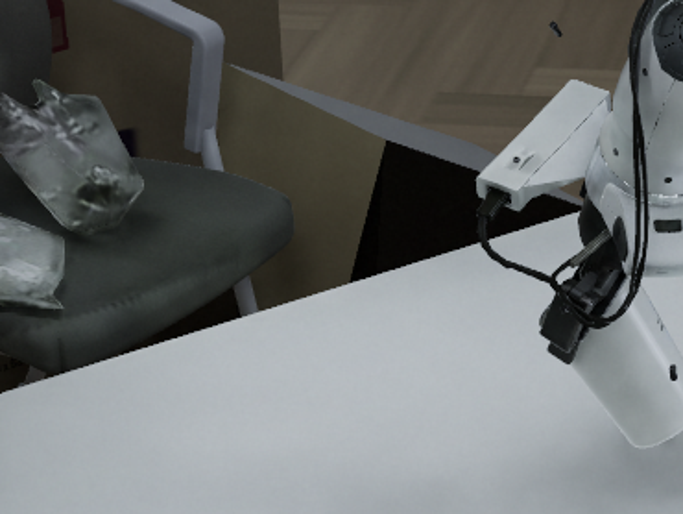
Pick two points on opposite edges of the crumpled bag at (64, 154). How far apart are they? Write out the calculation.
Actual span: about 17.5 cm
Endpoints: (37, 102), (105, 230)
Span in the image = sqrt((105 - 37)^2 + (230 - 102)^2) = 145 px
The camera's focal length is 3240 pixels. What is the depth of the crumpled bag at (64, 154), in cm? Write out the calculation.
Distance = focal length * actual span / span in the image = 3240 * 17.5 / 145 = 391.0 cm
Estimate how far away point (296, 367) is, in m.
2.846
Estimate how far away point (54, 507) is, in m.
2.624
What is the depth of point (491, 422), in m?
2.729
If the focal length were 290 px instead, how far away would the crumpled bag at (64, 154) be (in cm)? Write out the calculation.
Distance = focal length * actual span / span in the image = 290 * 17.5 / 145 = 35.0 cm
